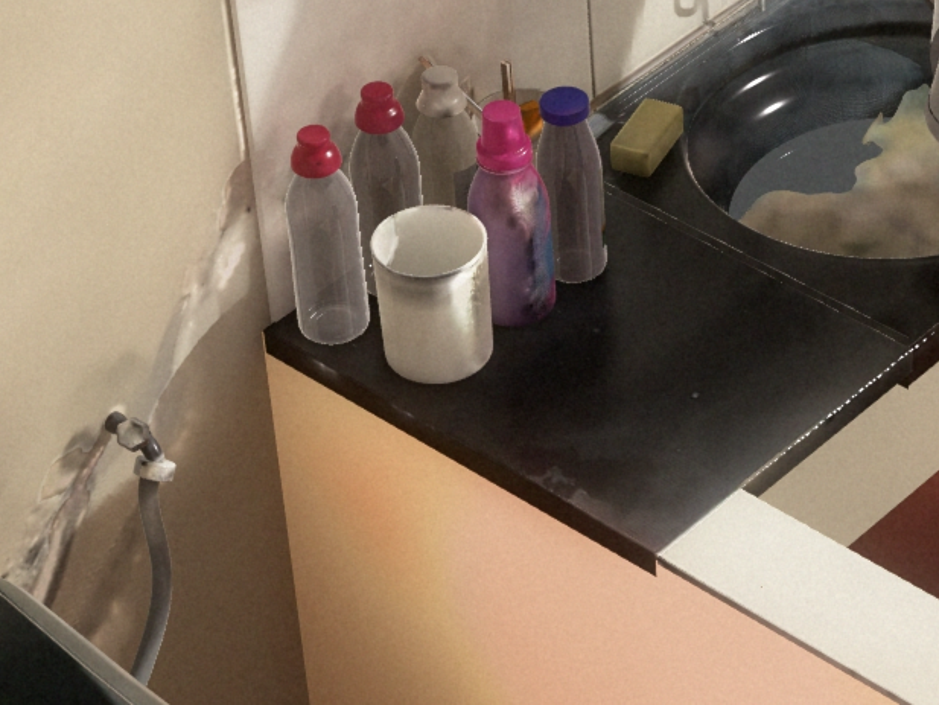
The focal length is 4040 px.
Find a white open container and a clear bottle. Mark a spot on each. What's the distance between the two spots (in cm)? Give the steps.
White open container: at (413, 244), depth ≈ 393.5 cm
Clear bottle: at (309, 218), depth ≈ 386.8 cm
Offset across the image ≈ 9.7 cm
Depth offset = 393.5 - 386.8 = 6.7 cm
Straight-line distance = √(offset across the image² + depth offset²) = √(9.7² + 6.7²) = 11.8 cm
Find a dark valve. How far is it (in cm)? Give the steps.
Position in the image: (143, 468)
Edges: (137, 419), (159, 645)
Size in pixels = √((159 - 137)² + (645 - 419)²) = 227 px
True size ≈ 22.6 cm
Distance = focal length × true size / size in pixels = 4040 × 22.6 / 227 = 402.2 cm
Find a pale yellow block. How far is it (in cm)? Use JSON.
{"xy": [638, 142], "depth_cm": 419.5}
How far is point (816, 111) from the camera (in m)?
4.453
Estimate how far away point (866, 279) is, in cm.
406.3
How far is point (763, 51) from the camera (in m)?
4.411
